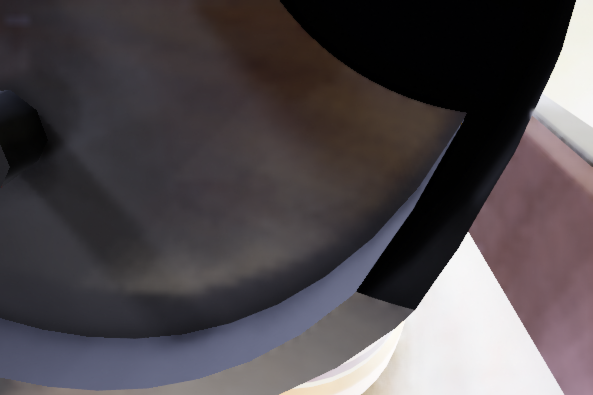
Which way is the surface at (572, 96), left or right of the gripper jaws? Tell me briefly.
The answer is right.
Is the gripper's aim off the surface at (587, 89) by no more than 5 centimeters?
No
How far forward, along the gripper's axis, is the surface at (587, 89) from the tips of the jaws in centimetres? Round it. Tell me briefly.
About 4 centimeters.
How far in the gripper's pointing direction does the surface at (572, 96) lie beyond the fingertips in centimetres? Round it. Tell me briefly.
4 centimeters in the pointing direction.
